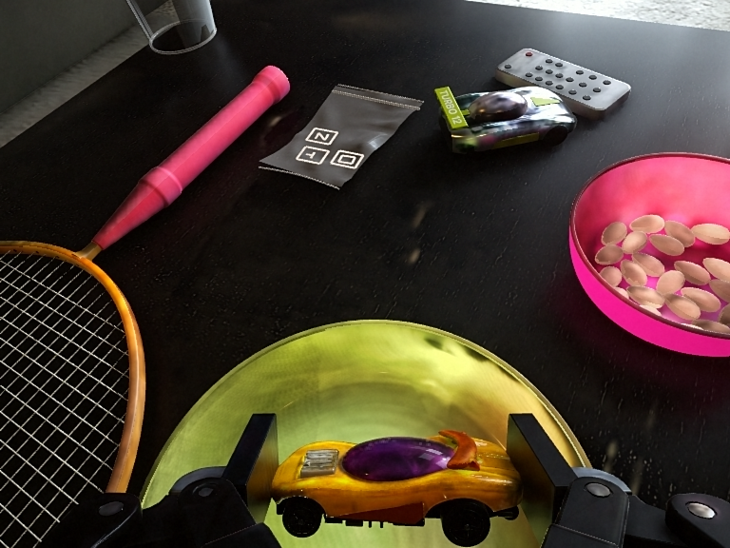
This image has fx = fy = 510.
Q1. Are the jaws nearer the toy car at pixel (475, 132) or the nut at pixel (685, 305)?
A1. The nut

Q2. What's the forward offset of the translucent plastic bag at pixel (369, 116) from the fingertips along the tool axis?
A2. Approximately 0.274 metres

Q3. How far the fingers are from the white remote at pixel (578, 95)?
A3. Approximately 0.323 metres

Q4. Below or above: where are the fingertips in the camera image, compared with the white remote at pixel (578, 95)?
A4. Below

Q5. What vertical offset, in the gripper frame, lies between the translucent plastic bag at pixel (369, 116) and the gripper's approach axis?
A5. 0.127 metres up

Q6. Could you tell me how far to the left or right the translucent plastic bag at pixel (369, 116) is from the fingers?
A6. 0.005 metres left

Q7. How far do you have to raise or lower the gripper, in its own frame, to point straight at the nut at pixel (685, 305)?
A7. 0.016 metres up

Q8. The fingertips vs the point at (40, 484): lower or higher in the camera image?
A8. Higher

